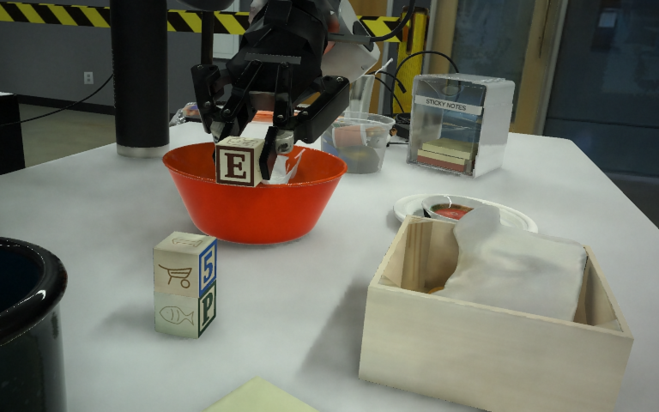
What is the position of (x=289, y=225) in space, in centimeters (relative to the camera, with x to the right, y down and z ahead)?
(-3.6, 1.7, 47.7)

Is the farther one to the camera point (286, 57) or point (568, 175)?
point (568, 175)

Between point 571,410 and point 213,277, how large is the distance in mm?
221

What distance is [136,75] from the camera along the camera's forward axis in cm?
70.8

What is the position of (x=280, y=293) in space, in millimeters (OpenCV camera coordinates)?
(-37, 66, 404)

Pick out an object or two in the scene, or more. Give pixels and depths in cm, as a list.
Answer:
- wooden block (232, 167): 38.2 cm

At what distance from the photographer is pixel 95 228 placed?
19.50 inches

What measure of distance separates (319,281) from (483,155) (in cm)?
45.2

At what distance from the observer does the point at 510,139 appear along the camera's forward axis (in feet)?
3.708

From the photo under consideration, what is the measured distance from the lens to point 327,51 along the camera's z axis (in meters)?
0.526

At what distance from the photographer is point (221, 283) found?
41.1 cm

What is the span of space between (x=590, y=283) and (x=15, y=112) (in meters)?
1.202

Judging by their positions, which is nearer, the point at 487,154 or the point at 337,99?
the point at 337,99

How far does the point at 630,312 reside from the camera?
0.418 meters

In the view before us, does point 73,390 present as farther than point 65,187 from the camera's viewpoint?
No

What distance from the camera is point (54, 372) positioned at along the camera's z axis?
20.6 cm

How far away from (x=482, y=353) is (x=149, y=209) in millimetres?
391

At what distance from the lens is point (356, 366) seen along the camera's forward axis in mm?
322
